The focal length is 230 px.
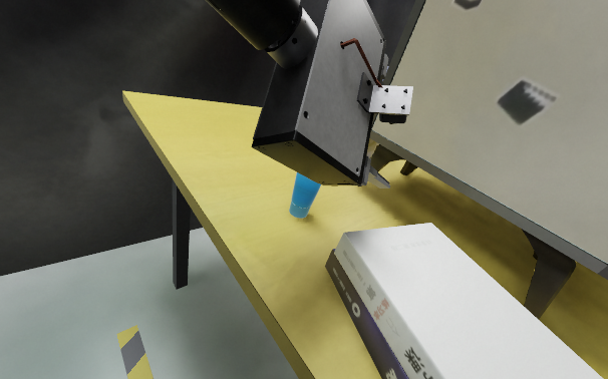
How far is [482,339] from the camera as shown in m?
0.181

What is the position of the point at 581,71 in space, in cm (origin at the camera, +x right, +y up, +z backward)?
(31.4, 13.2, -22.2)

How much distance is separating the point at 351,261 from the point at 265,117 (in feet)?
0.553

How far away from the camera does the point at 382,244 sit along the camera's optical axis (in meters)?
0.259

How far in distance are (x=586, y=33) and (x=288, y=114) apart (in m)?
0.348

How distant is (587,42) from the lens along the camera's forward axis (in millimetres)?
216

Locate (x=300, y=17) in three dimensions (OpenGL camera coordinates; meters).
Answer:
(0.001, 0.106, -0.148)

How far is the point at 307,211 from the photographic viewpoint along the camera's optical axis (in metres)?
0.372

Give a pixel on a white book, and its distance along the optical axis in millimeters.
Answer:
[453, 346], 170 millimeters

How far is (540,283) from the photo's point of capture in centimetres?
29.5

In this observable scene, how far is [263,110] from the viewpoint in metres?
0.173

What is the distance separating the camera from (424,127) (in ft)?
1.196

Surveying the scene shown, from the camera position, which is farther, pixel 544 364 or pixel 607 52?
pixel 607 52

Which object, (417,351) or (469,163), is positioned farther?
(469,163)

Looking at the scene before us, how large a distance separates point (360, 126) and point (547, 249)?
32.8 centimetres

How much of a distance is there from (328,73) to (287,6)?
0.043m

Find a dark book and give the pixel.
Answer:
(391, 370)

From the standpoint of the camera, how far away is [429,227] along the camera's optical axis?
31.8cm

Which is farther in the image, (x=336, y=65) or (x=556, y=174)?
(x=556, y=174)
